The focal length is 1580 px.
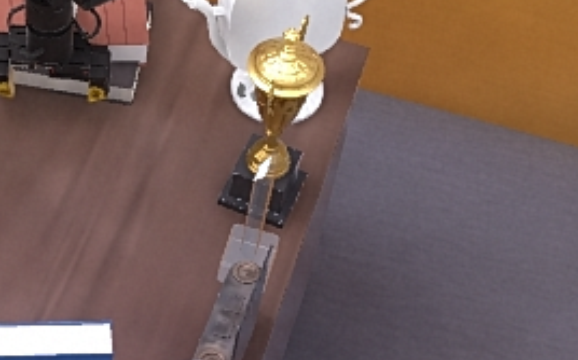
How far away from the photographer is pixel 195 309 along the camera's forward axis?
6.152 feet

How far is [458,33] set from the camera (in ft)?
9.020

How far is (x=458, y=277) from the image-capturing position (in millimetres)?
2701

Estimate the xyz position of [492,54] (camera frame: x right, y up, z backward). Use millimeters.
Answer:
(354, 217, -2771)

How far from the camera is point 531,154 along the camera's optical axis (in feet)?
9.448

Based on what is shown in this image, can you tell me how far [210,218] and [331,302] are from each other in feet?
2.364

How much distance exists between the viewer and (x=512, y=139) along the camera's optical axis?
2.895m

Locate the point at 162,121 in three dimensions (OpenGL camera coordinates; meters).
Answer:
(-0.163, 0.075, -2.036)

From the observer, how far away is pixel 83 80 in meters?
2.012

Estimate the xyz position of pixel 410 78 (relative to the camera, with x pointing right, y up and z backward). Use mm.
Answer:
(220, 183, -2869)

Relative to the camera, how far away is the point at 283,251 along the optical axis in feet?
6.366

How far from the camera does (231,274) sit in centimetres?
179.7

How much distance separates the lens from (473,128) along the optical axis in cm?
289.9
